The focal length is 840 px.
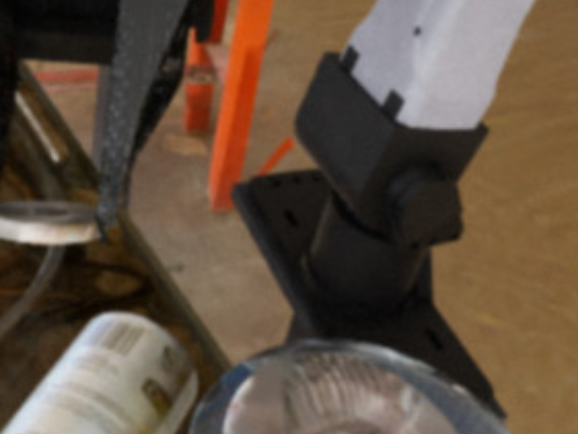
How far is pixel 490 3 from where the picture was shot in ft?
1.245

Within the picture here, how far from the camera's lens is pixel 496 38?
0.396 metres

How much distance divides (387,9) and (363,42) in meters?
0.022

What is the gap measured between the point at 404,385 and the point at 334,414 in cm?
2.7

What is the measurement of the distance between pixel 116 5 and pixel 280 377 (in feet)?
0.460

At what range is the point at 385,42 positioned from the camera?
1.322ft

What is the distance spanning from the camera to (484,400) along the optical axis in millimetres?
479

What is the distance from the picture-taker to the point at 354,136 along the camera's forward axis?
419 millimetres

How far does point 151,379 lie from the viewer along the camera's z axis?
388 millimetres

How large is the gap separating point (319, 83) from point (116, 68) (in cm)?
20.3

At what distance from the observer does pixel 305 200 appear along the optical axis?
0.570 metres

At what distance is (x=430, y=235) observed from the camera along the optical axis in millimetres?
455

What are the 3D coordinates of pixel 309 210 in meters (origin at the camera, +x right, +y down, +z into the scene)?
(0.013, -0.004, 0.564)

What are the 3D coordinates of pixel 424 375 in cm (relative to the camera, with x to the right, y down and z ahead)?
(4.9, 5.7, 32.2)

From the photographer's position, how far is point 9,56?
0.282 meters

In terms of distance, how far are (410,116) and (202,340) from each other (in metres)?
0.180

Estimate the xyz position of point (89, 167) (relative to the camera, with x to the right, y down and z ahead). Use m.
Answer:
(-0.139, -0.034, 0.573)
